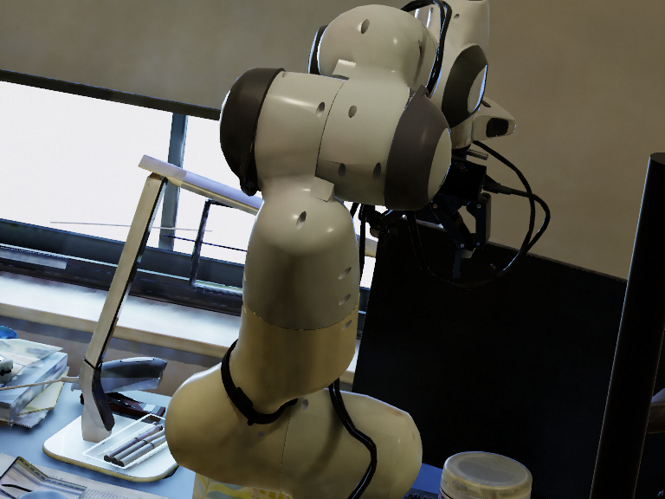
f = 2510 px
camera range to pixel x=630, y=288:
1.84 m
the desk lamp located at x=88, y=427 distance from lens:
3.38 m
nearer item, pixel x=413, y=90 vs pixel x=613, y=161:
pixel x=413, y=90
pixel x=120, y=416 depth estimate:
3.48 m
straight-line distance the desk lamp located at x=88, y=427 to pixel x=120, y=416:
0.11 m
